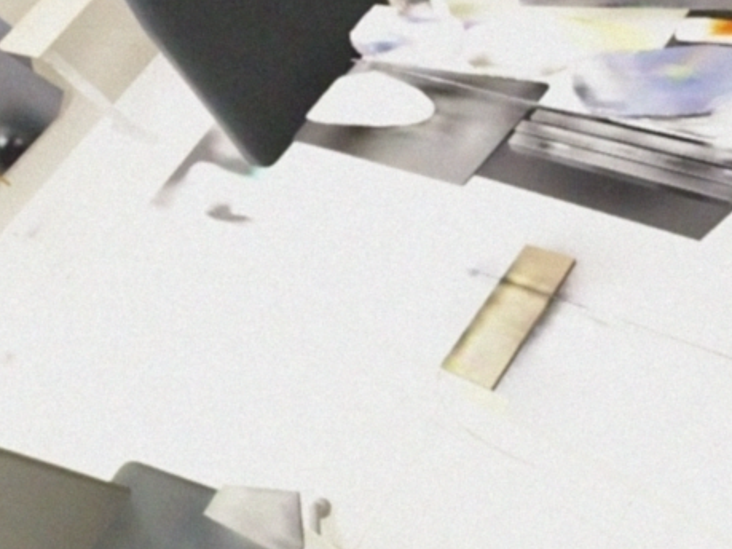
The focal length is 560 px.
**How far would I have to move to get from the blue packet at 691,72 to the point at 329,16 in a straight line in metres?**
0.622

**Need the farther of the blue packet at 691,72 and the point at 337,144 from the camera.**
point at 337,144

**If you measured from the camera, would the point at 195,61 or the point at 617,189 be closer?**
point at 617,189

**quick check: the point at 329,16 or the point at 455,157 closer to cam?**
point at 455,157

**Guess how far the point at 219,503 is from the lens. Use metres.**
0.734

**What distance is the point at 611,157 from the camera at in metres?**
0.696

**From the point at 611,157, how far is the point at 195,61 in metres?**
0.649

